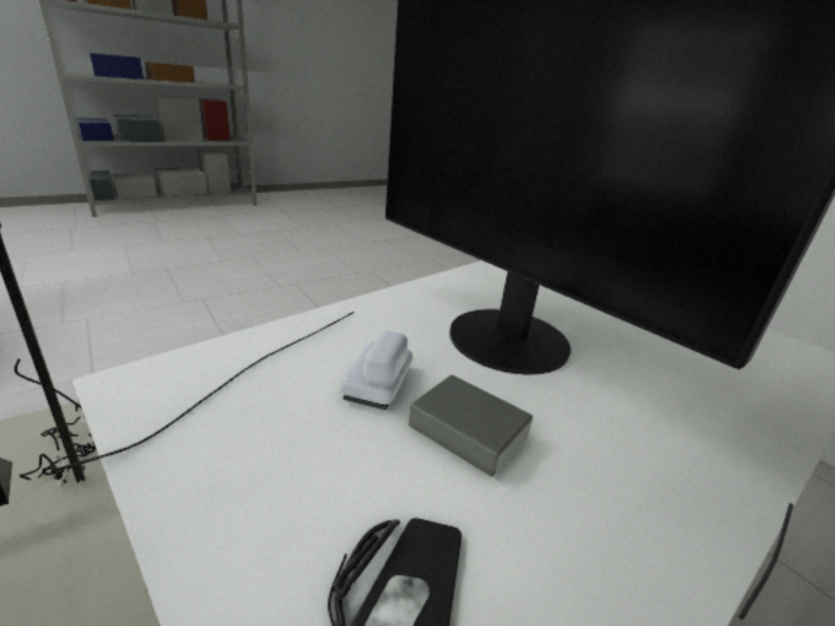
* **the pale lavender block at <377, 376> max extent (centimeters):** 10
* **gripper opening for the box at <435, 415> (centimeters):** 12
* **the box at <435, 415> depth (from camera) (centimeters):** 52
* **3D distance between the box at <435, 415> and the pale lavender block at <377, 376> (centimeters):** 9
